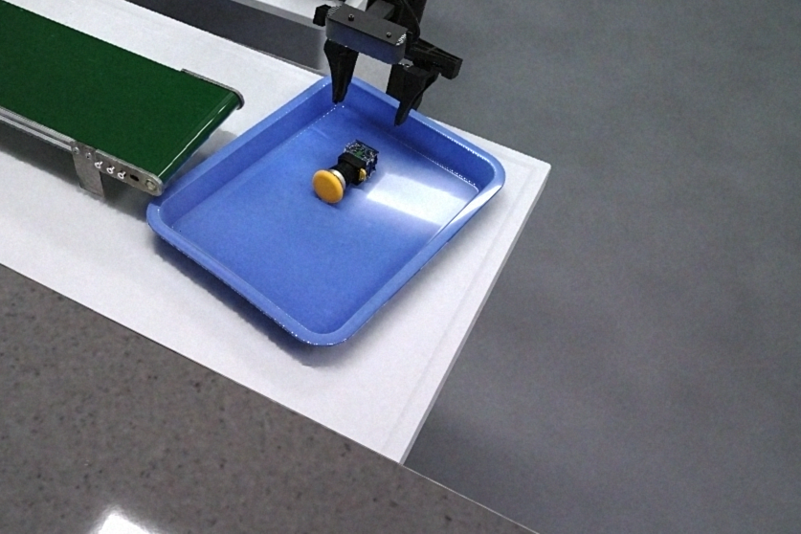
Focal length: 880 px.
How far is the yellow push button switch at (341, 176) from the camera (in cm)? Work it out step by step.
True size ~ 8.0 cm
Endpoints: (320, 197), (372, 148)
Apparent size = sqrt((372 - 320)**2 + (197 - 148)**2) = 71 px
Distance from the camera = focal length * true size / apparent size = 880 * 8.0 / 71 = 99.2 cm
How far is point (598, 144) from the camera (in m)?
2.141
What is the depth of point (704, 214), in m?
2.009
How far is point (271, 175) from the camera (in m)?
0.955
